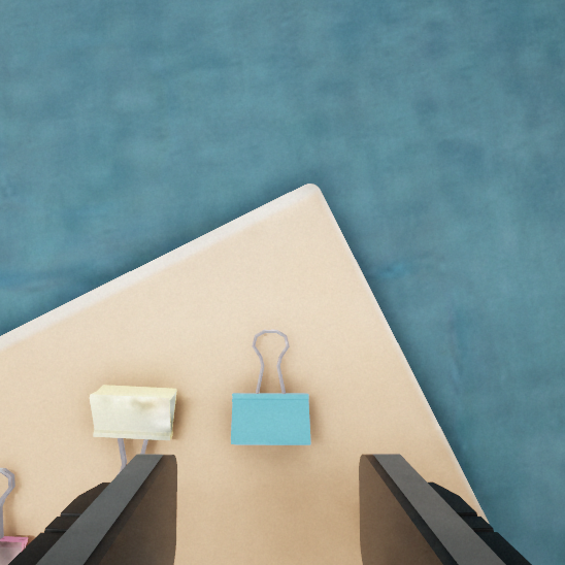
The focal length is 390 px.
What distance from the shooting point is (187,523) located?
0.13m

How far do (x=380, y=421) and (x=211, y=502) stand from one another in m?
0.06

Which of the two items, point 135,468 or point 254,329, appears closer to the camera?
point 135,468

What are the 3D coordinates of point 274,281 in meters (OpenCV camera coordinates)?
(-0.003, 0.000, 0.137)

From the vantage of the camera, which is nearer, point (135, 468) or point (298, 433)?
point (135, 468)

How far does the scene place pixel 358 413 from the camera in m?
0.14

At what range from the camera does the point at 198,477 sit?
5.17 inches

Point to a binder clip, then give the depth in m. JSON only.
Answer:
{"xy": [294, 429], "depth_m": 0.125}

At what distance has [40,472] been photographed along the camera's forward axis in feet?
0.42

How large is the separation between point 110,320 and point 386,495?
10.6cm

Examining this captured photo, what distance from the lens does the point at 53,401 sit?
0.13 m

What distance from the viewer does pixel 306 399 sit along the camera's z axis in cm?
12.9

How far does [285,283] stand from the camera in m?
0.14

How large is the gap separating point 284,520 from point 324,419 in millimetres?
36

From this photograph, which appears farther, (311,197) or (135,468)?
(311,197)

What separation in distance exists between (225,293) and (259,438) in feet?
0.16

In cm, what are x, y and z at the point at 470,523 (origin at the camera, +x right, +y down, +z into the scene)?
(2.7, 3.5, 5.8)

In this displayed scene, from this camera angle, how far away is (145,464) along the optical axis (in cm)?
6.6
